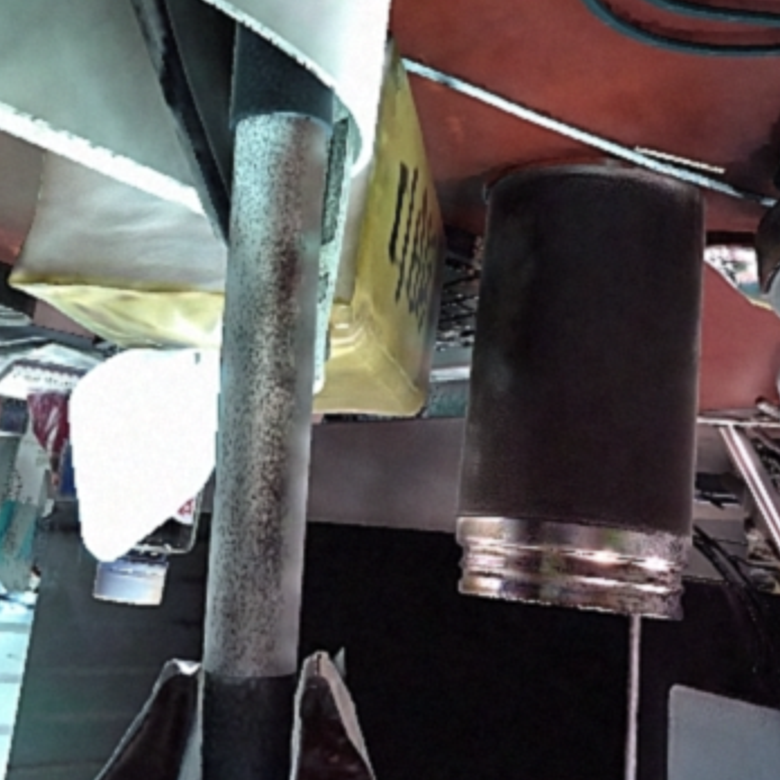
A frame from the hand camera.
The left/right displacement of the black thermos near (x=596, y=291) relative to the tool tip is 92mm right.
To be level with the black thermos near (x=596, y=291), the gripper must still advance 237mm.
